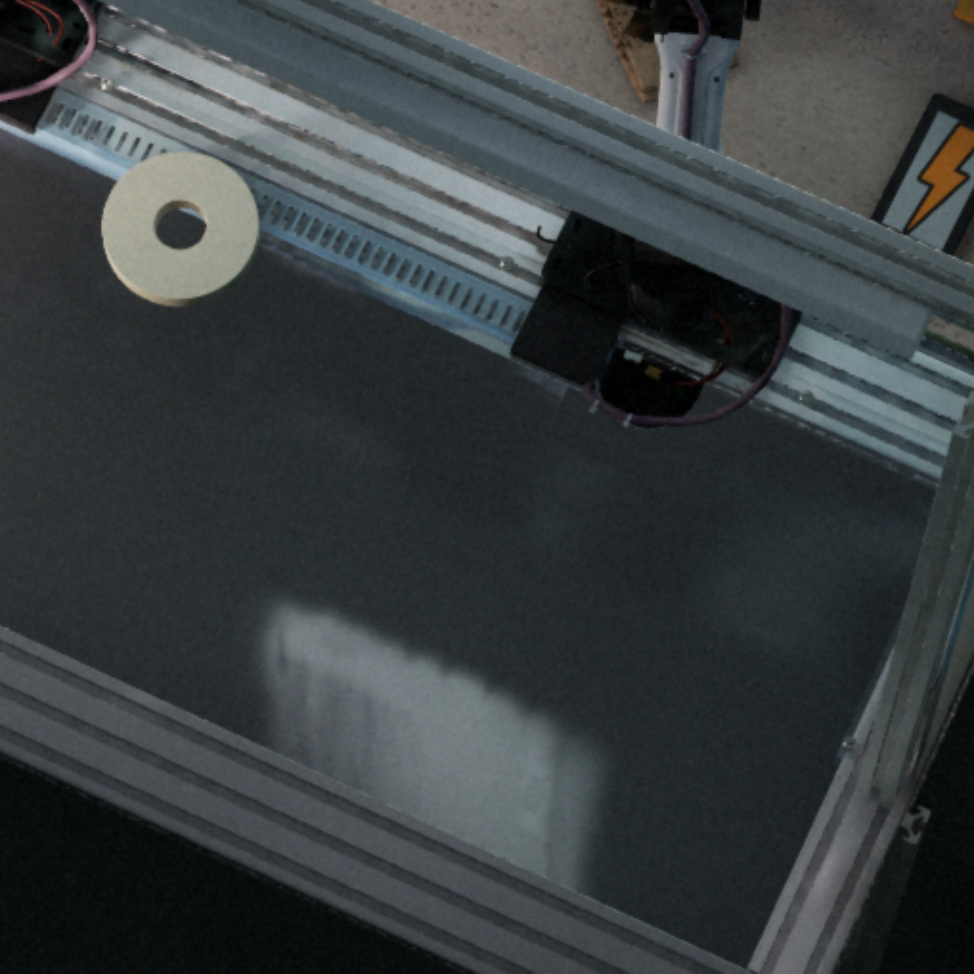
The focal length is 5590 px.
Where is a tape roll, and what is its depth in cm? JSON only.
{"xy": [230, 255], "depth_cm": 437.8}
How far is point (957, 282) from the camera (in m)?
3.362
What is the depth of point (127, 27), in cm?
446.3
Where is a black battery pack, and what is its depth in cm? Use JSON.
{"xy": [936, 180], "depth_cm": 439.6}
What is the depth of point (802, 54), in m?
4.459
